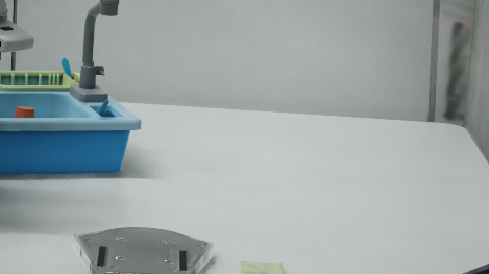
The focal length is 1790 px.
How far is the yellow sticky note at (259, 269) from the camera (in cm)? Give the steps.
Real size ≈ 6.2 cm
Edge pixels: (240, 269), (284, 270)
Size in the image = √((284 − 240)² + (270 − 269)²) = 44 px
Distance from the camera = focal length × real size ÷ size in the image = 1790 × 6.2 ÷ 44 = 252.2 cm
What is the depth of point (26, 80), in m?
3.248
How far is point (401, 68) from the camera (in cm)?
361.0
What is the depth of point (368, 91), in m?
3.617
